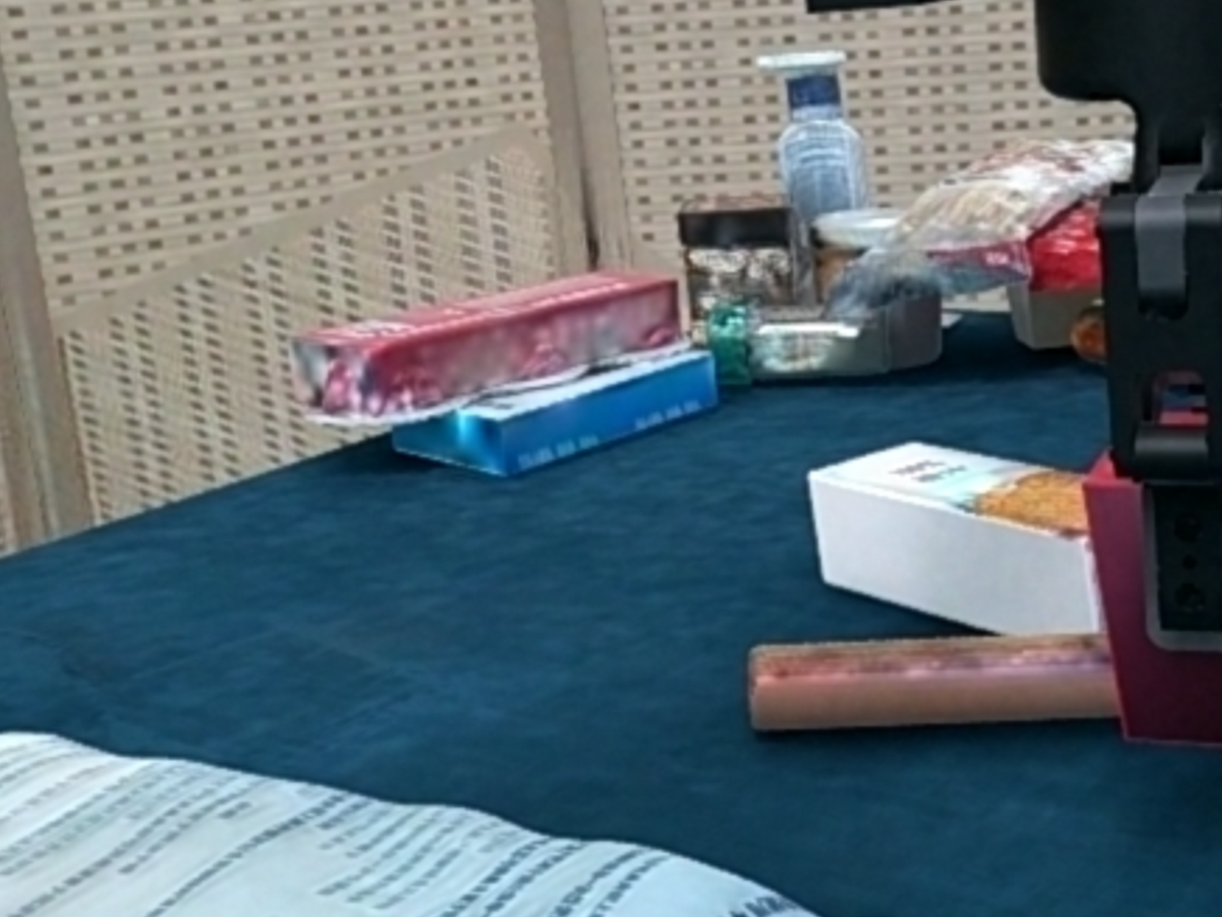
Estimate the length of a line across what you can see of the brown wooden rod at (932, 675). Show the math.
True span: about 2.3 cm
Edge pixels: (931, 639), (935, 722)
Span in pixels = sqrt((935 - 931)^2 + (722 - 639)^2) = 83 px
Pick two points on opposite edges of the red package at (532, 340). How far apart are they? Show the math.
True span: about 19.8 cm
Edge pixels: (294, 390), (680, 310)
Span in pixels = sqrt((680 - 294)^2 + (390 - 310)^2) = 394 px
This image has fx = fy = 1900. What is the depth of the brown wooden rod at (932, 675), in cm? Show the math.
Depth = focal length * true span / span in pixels = 1900 * 2.3 / 83 = 52.7 cm
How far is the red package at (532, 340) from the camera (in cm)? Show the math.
Depth = focal length * true span / span in pixels = 1900 * 19.8 / 394 = 95.5 cm
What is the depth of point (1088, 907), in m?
0.438
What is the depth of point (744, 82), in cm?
170.5
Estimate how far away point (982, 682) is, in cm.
53.2
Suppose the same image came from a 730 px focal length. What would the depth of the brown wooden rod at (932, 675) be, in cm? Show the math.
Depth = focal length * true span / span in pixels = 730 * 2.3 / 83 = 20.2 cm
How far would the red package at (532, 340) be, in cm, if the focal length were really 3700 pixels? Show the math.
Depth = focal length * true span / span in pixels = 3700 * 19.8 / 394 = 185.9 cm
